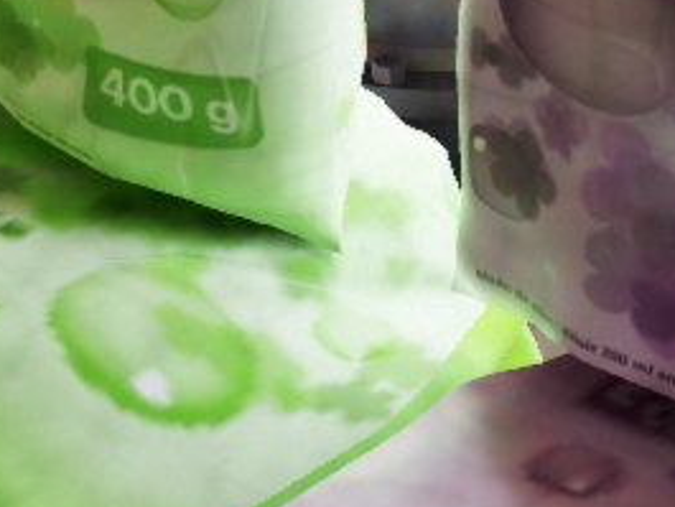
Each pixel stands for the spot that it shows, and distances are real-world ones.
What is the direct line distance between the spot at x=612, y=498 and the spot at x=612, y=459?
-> 0.9 cm
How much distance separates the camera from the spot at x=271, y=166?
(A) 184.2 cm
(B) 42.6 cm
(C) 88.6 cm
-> (B)
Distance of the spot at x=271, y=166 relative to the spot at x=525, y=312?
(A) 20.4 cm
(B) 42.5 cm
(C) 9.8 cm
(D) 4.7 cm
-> (D)
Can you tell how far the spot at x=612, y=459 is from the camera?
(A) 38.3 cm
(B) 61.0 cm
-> (A)
